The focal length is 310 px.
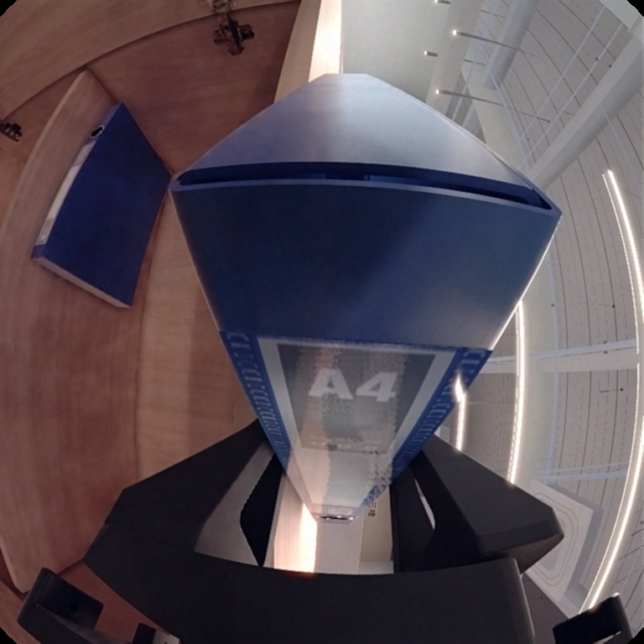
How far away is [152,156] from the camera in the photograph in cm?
50.4

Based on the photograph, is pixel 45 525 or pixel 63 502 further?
pixel 63 502

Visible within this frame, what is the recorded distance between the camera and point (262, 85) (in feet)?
1.34

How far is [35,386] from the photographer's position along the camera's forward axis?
1.002 feet

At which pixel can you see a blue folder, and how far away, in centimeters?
(407,249), 2.5 centimeters

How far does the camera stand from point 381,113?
0.04 meters

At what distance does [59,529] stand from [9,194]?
804 mm

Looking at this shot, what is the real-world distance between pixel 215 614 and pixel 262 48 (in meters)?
0.55

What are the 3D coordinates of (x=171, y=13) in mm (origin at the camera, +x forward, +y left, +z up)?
(234, 212, 435)

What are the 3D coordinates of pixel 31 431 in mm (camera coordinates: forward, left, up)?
(285, 430, -162)

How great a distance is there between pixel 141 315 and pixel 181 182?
2.264 ft

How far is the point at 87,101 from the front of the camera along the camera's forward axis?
31.8 cm

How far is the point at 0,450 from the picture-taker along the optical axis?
8.64 inches

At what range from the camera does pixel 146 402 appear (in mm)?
574

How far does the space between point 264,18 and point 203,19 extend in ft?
0.30

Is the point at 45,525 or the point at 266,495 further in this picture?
the point at 45,525

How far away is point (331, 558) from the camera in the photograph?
107.8 centimetres

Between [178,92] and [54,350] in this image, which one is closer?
[54,350]
